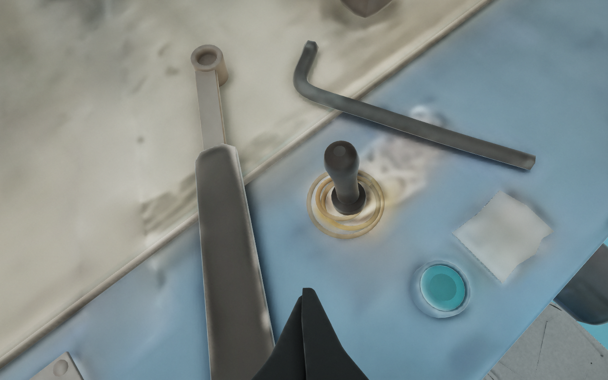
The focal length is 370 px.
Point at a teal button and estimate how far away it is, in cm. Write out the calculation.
Location: (436, 283)
Endpoints: (427, 302), (457, 273)
Apparent size = √((457 - 427)² + (302 - 273)²) = 42 px
True size ≈ 2.3 cm
Distance = focal length × true size / apparent size = 370 × 2.3 / 42 = 20.3 cm
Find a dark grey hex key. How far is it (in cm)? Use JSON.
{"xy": [309, 91], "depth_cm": 24.1}
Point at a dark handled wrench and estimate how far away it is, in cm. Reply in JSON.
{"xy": [221, 238], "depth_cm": 20.1}
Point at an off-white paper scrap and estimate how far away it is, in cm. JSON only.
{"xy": [499, 226], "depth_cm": 21.8}
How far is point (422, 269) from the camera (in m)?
0.20
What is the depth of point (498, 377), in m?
0.63
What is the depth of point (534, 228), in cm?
21.7
